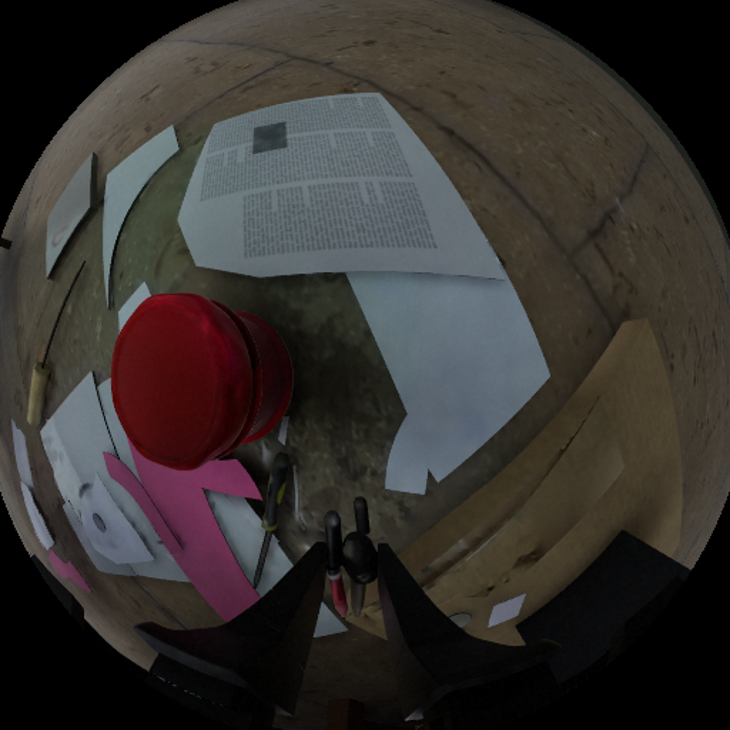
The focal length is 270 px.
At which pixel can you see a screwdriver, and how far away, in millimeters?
(280,469), 157 millimeters

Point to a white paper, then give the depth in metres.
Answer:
(472, 347), 0.171 metres

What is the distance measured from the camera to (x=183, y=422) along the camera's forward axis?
0.301ft

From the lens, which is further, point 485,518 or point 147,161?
point 147,161

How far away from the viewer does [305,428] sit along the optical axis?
17.1 centimetres

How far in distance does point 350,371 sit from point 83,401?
29.0 centimetres

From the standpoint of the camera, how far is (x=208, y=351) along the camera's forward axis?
9.2 cm

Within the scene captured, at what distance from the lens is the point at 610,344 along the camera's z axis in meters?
0.171

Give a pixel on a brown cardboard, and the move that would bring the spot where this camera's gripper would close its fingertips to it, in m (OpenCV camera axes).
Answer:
(522, 518), offset (0.108, 0.021, 0.038)

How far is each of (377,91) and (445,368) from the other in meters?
0.300

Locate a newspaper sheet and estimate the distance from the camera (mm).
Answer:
(314,190), 172 mm

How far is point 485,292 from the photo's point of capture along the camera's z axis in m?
0.172

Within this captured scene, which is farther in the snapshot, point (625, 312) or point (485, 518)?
point (625, 312)

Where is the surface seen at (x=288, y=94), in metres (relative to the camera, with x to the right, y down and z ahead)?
(-0.085, -0.302, 0.178)

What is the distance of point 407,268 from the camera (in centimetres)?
16.9

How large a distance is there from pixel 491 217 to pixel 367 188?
3.99 inches

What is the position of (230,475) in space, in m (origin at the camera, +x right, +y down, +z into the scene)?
(-0.093, 0.077, 0.157)

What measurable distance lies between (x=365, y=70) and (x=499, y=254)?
0.292m

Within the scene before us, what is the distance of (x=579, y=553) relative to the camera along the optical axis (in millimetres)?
137

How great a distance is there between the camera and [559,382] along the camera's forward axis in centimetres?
17.3

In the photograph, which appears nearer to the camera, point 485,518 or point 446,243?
point 485,518
